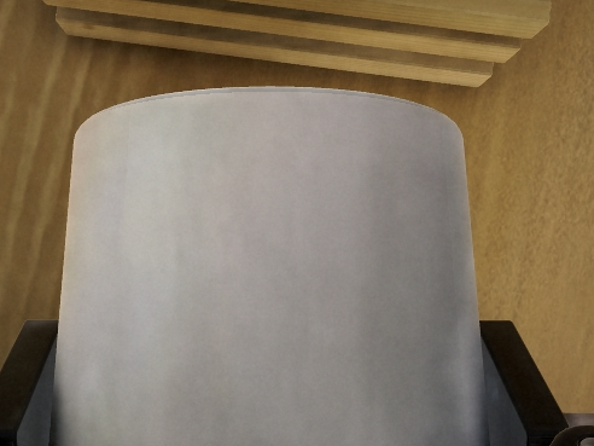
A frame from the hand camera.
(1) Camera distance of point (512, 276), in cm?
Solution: About 24.4 centimeters.
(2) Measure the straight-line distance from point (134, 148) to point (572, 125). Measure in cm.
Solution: About 14.7 centimeters.
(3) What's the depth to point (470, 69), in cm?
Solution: About 23.2 centimeters.
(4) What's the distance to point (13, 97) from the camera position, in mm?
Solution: About 241 millimeters.
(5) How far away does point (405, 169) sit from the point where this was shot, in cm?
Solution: About 13.7 centimeters.
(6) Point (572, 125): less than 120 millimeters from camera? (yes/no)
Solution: No.
